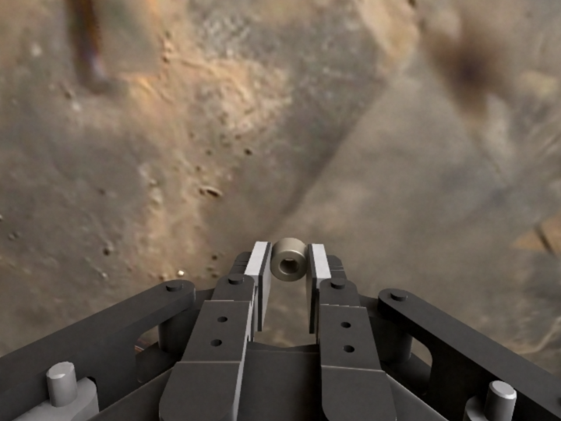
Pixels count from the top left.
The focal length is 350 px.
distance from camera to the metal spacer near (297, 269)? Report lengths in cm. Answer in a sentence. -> Seen from the camera, the metal spacer near (297, 269) lies at a depth of 15.4 centimeters.
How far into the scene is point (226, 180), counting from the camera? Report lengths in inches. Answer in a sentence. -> Point (226, 180) is at a depth of 7.2 inches.
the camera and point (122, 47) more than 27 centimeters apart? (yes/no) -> No.
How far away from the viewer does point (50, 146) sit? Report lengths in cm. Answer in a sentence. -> The distance from the camera to point (50, 146) is 18.1 centimeters.
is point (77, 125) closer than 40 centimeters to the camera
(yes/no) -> Yes.
